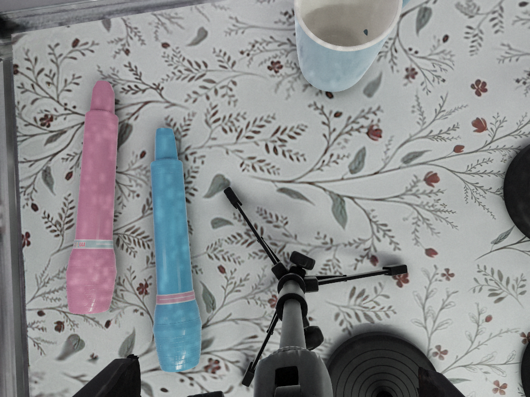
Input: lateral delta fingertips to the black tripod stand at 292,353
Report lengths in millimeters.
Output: Right 5 mm
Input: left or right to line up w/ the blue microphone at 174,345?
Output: Left
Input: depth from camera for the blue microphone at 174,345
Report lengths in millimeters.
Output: About 339 mm
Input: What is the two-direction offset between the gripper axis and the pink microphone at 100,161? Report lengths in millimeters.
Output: Left 182 mm, down 53 mm
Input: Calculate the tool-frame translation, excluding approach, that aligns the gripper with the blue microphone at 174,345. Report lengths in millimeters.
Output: Left 94 mm, down 188 mm
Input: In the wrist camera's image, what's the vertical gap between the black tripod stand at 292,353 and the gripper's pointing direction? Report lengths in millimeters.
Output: Up 3 mm
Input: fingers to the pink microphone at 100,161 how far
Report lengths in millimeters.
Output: About 334 mm
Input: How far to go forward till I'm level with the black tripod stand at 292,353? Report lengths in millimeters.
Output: About 8 mm
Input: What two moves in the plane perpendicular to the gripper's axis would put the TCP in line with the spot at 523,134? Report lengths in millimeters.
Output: Right 242 mm, down 31 mm
